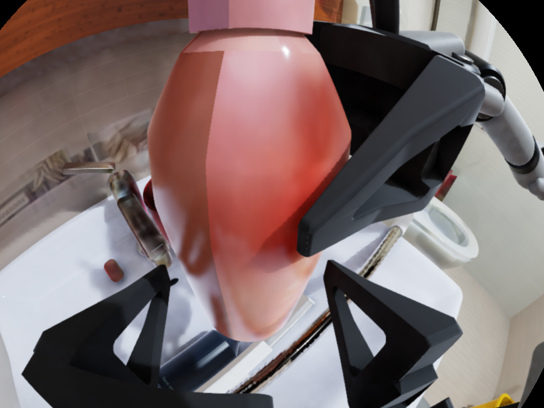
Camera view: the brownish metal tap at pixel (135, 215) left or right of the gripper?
Left.
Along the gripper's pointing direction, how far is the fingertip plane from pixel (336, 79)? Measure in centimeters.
About 4.1 cm.
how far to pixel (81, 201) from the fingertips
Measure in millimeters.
About 288 mm.
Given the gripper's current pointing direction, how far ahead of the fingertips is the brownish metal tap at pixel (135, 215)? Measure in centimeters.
About 10.0 cm.
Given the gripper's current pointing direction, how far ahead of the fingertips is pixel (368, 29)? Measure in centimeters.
About 0.9 cm.
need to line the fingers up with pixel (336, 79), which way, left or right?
Right.
